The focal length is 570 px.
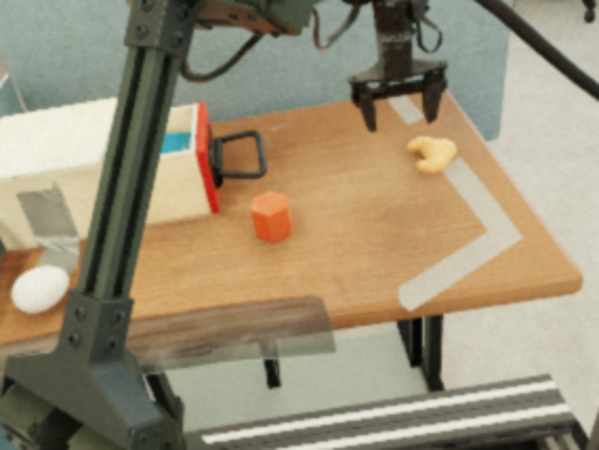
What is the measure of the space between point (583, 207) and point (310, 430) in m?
1.42

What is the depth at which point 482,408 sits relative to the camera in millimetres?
443

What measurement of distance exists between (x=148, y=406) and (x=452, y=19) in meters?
0.69

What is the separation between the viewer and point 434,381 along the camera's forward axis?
1219 mm

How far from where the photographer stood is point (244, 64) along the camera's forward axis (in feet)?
2.60

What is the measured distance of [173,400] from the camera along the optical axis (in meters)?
1.22

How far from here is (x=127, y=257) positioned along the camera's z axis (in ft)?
0.96

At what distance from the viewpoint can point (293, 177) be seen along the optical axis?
27.67 inches

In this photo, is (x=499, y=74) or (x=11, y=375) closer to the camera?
(x=11, y=375)

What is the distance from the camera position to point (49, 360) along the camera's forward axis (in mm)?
294

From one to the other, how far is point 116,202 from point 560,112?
2025 mm

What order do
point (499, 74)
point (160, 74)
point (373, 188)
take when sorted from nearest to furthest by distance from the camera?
point (160, 74), point (373, 188), point (499, 74)

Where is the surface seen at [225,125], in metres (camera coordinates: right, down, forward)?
(-0.110, -0.148, 0.828)

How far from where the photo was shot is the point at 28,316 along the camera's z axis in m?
0.57

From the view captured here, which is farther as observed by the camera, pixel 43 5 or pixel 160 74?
pixel 43 5

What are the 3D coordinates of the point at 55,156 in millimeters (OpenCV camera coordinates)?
(-268, -75, 604)

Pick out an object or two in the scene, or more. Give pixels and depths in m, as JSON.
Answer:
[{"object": "drawer", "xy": [186, 179], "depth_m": 0.628}, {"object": "white egg", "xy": [32, 293], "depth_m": 0.544}]
